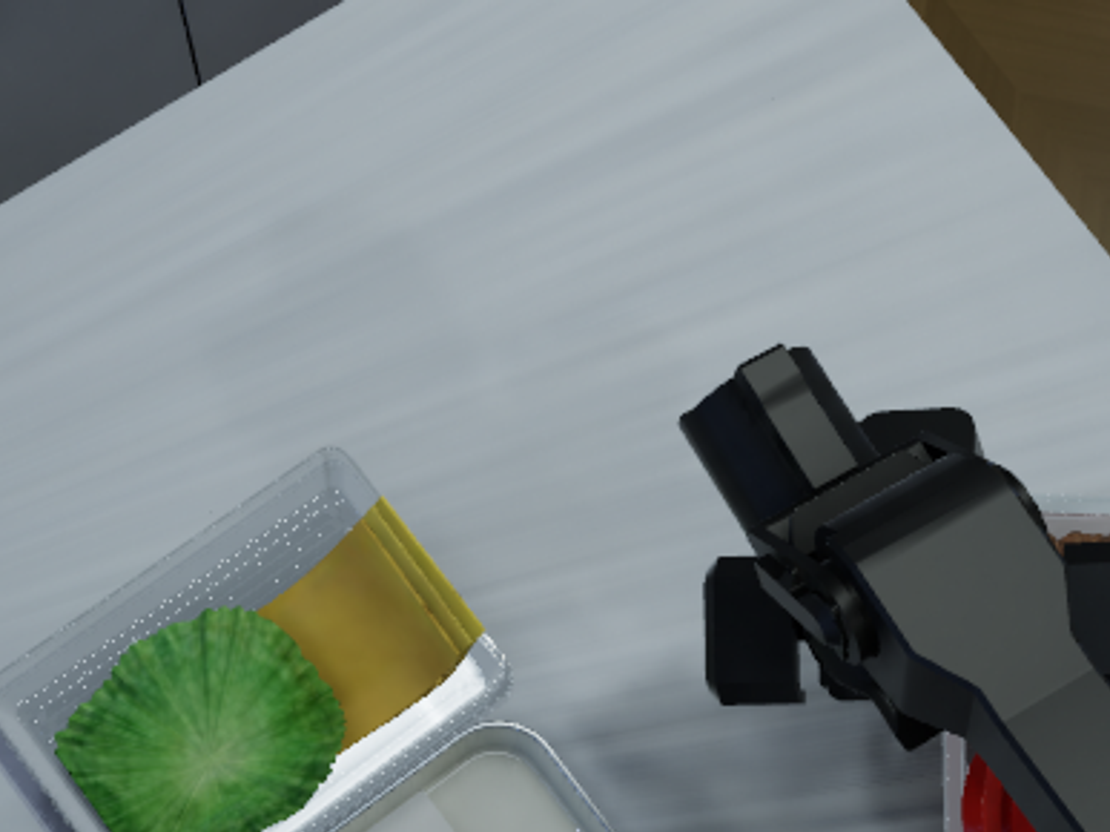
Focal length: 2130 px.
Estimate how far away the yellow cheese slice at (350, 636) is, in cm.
95.8
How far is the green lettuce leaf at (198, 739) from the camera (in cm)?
90.9
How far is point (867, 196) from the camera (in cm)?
109.0
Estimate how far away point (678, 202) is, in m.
1.08
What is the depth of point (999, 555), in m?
0.68
